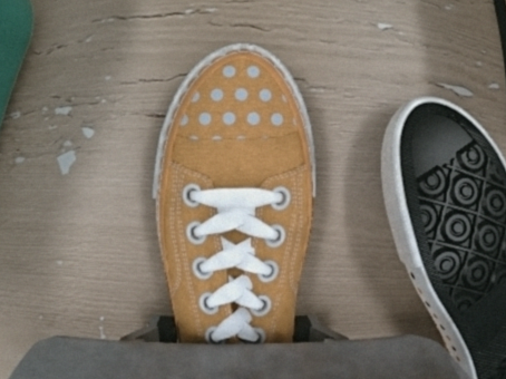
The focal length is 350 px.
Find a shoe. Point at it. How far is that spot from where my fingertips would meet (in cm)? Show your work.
Where the fingertips would meet: pixel (234, 325), depth ≈ 21.2 cm
Shoe: pixel (232, 154), depth ≈ 16.0 cm
Ahead = object depth - fingertip depth = 16.0 - 21.2 = -5.2 cm
Right of the fingertips ≈ -0.1 cm
Down from the fingertips ≈ -9.4 cm
Total distance = sqrt(ahead^2 + right^2 + down^2) = sqrt((-5.2)^2 + (-0.1)^2 + (-9.4)^2) = 10.7 cm
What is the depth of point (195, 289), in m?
0.176
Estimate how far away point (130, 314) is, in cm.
23.6
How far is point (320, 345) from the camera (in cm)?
15.4
